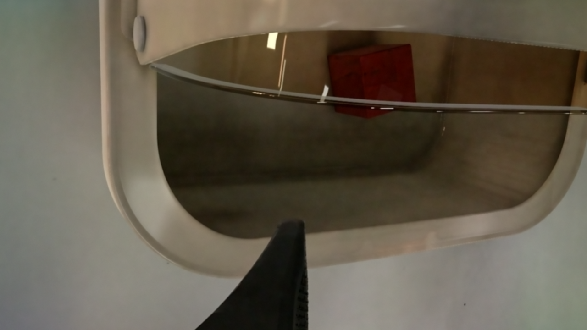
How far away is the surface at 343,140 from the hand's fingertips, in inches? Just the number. 12.2
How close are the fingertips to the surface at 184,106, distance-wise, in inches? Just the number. 10.9
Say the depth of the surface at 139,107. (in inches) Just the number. 8.6
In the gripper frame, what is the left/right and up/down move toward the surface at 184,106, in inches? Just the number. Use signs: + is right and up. [-5.3, -1.7]
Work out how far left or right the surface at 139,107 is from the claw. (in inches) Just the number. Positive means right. -4.7
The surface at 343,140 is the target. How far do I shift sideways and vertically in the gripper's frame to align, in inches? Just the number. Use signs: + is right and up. [-0.4, -3.7]
